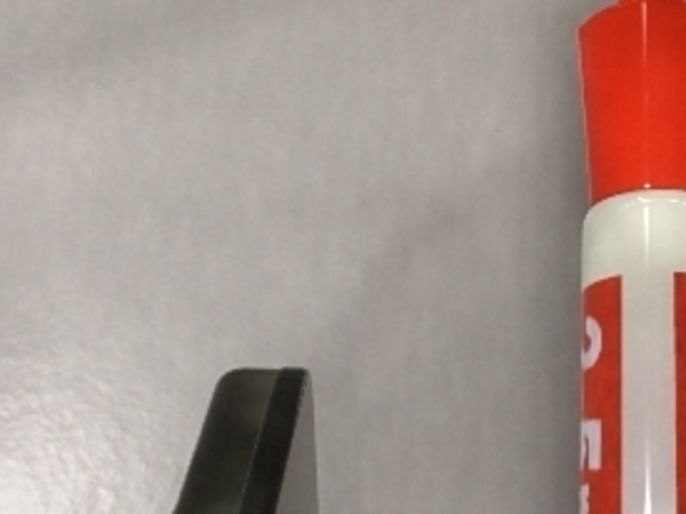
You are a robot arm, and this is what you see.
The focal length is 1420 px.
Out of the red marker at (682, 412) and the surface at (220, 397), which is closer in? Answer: surface at (220, 397)
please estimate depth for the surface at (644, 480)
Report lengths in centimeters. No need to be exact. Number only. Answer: 15
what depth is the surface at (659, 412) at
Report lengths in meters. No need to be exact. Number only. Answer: 0.15
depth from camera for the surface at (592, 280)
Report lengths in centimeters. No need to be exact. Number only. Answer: 16
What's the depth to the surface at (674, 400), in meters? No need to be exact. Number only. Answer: 0.15
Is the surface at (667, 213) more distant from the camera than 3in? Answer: Yes.
